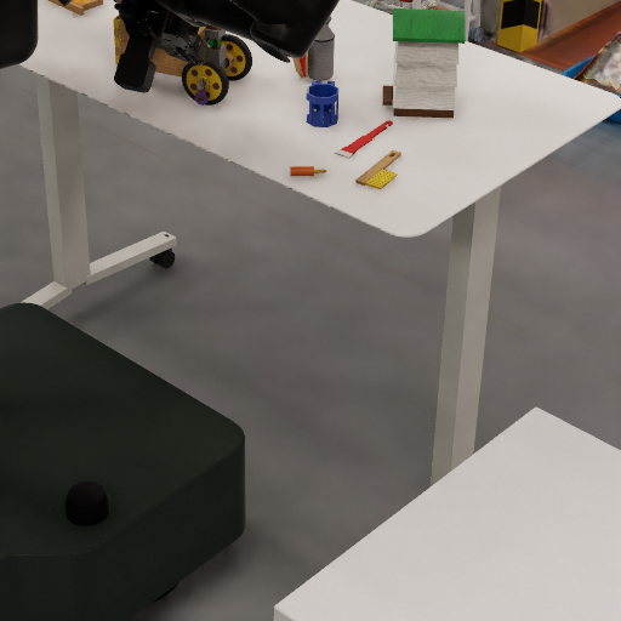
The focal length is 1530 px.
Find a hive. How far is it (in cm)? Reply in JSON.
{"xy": [422, 70], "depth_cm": 240.7}
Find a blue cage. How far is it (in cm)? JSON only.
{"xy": [320, 101], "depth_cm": 239.1}
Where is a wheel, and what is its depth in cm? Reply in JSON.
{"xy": [191, 73], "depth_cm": 244.9}
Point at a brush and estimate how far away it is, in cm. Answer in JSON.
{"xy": [377, 181], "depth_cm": 226.8}
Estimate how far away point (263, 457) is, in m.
2.968
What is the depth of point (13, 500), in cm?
237.6
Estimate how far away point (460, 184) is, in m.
2.275
